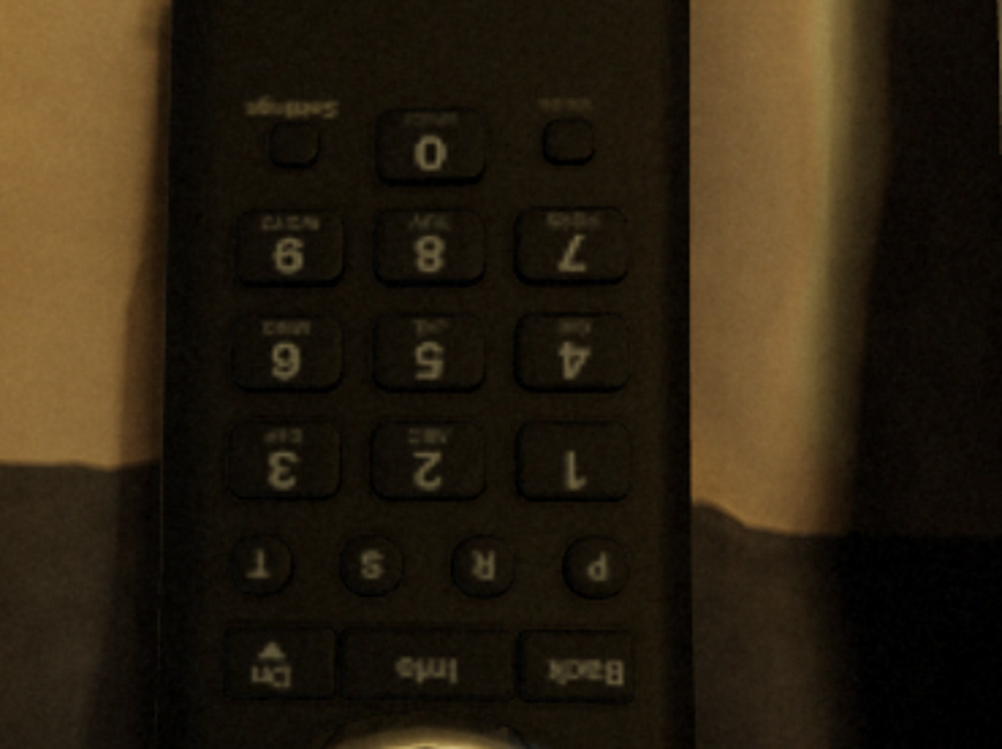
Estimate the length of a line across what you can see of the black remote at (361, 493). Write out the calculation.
True size ≈ 4.7 cm
Edge pixels: (160, 493), (691, 493)
Size in pixels = 691 - 160 = 531 px
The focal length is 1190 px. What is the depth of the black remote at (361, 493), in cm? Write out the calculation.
Depth = focal length · true size / size in pixels = 1190 · 4.7 / 531 = 10.5 cm
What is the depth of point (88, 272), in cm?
12.3
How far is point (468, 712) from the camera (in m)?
0.101
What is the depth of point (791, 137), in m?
0.123
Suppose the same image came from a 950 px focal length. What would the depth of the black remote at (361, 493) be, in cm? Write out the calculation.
Depth = focal length · true size / size in pixels = 950 · 4.7 / 531 = 8.4 cm
